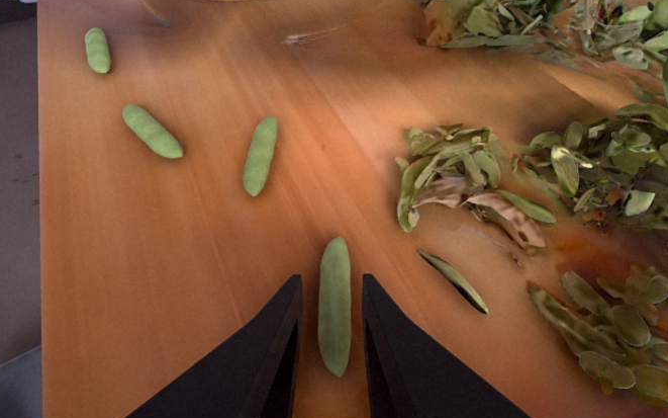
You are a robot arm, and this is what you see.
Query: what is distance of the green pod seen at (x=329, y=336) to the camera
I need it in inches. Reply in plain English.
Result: From the lens, the green pod seen at (x=329, y=336) is about 4.7 inches away.
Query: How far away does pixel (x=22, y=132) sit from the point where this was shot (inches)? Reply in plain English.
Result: The depth of pixel (x=22, y=132) is 48.6 inches.
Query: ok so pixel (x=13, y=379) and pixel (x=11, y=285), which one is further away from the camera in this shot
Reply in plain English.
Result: Between pixel (x=13, y=379) and pixel (x=11, y=285), the one lying at greater depth is pixel (x=11, y=285).
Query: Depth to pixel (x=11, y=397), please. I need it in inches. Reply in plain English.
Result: As far as I can tell, pixel (x=11, y=397) is 24.3 inches from the camera.
